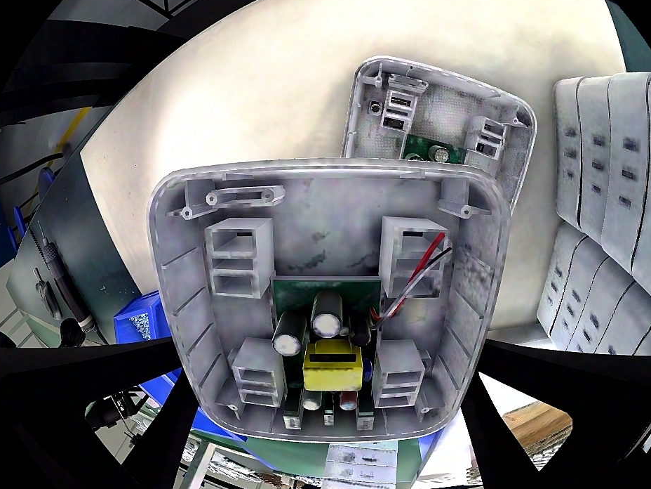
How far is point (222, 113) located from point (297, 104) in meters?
0.05

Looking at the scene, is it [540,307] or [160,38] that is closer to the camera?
[540,307]

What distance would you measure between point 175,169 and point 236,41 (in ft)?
0.33

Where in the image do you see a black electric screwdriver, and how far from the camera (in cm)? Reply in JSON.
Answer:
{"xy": [78, 311], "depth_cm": 29.4}

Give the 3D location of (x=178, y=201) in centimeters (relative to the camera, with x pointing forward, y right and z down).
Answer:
(6.6, -4.3, -1.3)

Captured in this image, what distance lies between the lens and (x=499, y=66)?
0.09 m

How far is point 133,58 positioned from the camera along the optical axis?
23.4 centimetres

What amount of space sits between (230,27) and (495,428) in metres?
0.23

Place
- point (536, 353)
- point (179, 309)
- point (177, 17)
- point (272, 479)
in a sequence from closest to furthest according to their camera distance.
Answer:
point (536, 353) → point (179, 309) → point (177, 17) → point (272, 479)

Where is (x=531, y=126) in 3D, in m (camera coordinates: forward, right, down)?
(0.087, 0.101, -0.059)

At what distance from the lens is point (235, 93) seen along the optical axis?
131 millimetres

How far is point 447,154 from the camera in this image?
10.6 cm

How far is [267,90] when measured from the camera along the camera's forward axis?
128 millimetres

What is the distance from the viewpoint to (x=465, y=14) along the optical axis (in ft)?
0.28

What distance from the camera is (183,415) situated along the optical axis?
2.44 inches

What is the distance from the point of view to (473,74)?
0.330ft

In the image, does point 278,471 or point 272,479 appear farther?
point 272,479

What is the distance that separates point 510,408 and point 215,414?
0.29 metres
